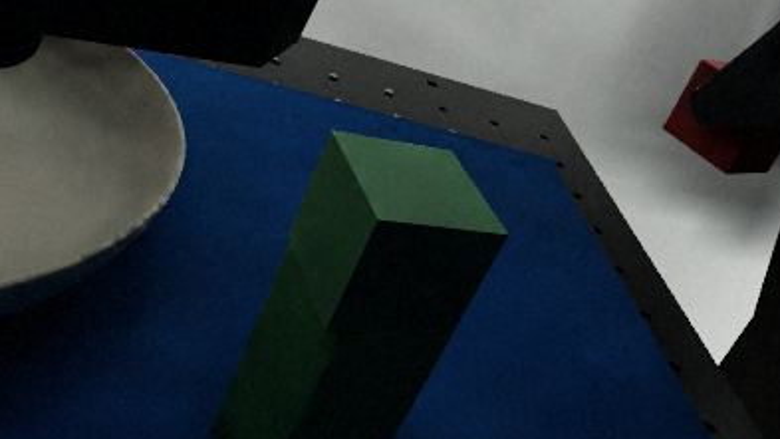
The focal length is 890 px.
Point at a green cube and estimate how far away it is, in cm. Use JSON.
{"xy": [382, 257], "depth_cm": 16.1}
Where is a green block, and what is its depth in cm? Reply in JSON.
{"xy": [302, 438], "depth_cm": 18.4}
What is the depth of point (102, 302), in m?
0.240
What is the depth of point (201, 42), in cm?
10.0
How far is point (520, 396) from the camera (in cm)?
27.0
